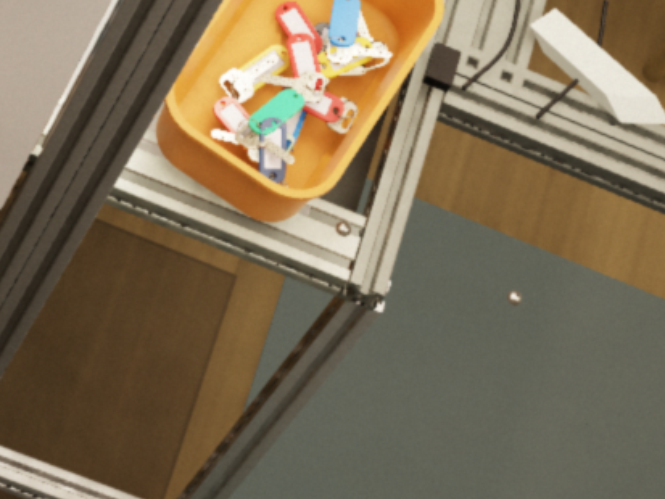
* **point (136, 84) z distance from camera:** 2.32 meters.
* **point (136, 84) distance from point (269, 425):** 0.54 meters.
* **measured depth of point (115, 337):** 3.30 meters.
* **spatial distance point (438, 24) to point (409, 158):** 0.11 meters.
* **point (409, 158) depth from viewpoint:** 2.58 meters.
